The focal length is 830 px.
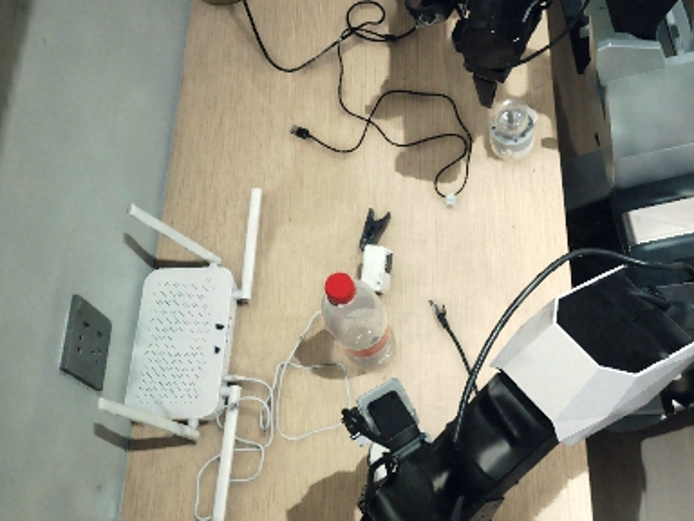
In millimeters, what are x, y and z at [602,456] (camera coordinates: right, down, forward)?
(510, 391, 1632)

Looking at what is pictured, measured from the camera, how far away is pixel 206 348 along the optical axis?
3.381 feet

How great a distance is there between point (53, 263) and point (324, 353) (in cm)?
33.8

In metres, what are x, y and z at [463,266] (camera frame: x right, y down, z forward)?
(0.148, 0.008, 1.047)

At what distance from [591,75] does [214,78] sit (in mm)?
554

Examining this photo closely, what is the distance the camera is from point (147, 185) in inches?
44.76

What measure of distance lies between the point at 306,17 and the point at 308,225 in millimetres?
360

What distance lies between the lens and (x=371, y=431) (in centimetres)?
68.4

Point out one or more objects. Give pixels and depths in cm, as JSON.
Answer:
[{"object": "black clip", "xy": [378, 227], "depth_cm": 107.3}, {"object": "clear water bottle", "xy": [375, 348], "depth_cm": 93.7}, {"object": "dark wall socket plate", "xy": [89, 322], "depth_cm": 94.1}, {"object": "white router", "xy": [178, 364], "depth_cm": 102.9}, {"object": "black usb cable", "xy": [304, 131], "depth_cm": 117.2}, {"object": "white adapter", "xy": [378, 265], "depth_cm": 101.6}]

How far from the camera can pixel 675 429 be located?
1.625m

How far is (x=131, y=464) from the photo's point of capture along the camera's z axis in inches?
40.46

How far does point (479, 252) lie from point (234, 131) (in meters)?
0.410

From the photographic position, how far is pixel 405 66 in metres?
1.197

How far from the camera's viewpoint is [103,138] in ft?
3.356

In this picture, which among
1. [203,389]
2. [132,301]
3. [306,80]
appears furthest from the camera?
[306,80]

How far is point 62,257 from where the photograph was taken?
0.913m

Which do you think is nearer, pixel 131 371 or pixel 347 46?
pixel 131 371

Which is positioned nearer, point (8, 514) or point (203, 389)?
point (8, 514)
